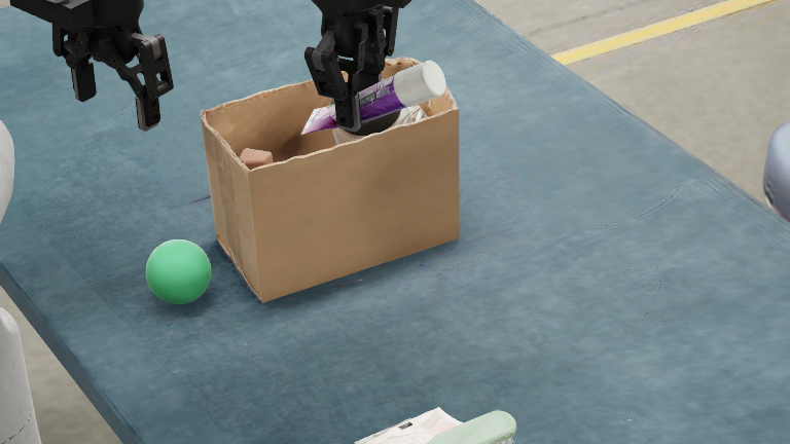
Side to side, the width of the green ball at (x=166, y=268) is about 6 centimeters.
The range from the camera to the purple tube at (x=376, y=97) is 191 centimeters.
